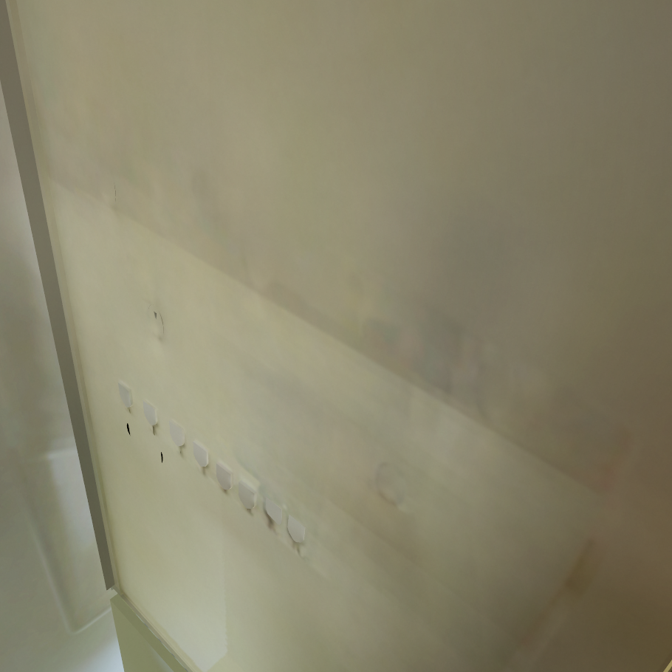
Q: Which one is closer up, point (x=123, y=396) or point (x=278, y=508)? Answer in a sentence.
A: That would be point (x=278, y=508).
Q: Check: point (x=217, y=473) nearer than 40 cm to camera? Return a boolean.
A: False
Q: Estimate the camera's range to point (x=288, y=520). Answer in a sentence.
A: The camera is 64.4 cm from point (x=288, y=520).
